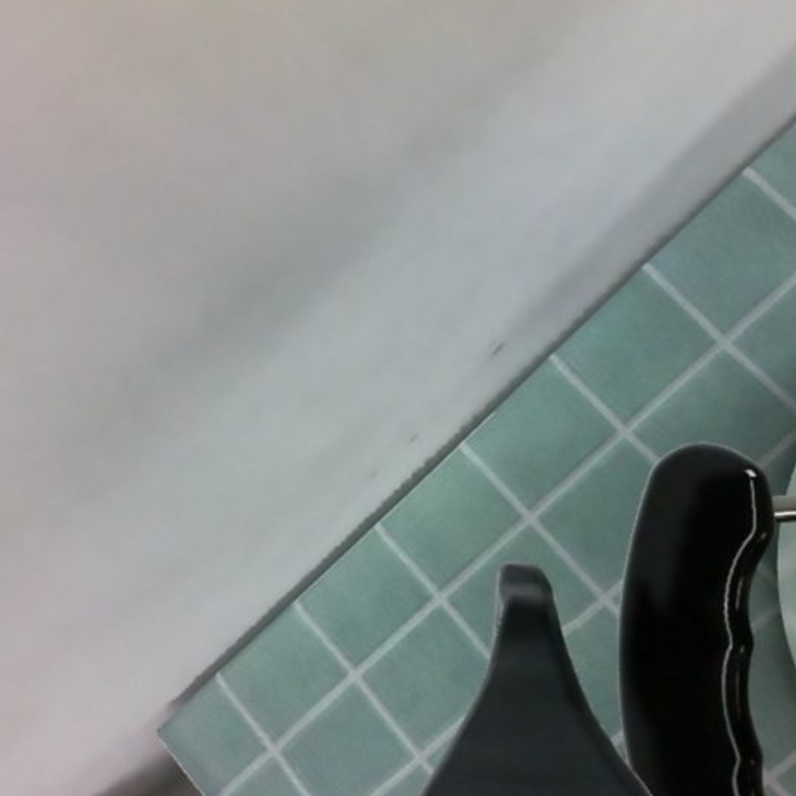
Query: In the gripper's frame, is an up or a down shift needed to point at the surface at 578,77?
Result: Up
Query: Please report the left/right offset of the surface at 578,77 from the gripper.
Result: Left 1.2 centimetres
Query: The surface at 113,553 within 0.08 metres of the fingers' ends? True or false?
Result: False
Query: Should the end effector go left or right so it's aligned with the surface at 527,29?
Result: Left
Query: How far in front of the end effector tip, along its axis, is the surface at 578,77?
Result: 5.0 centimetres
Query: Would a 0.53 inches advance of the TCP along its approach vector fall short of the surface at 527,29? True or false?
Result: True
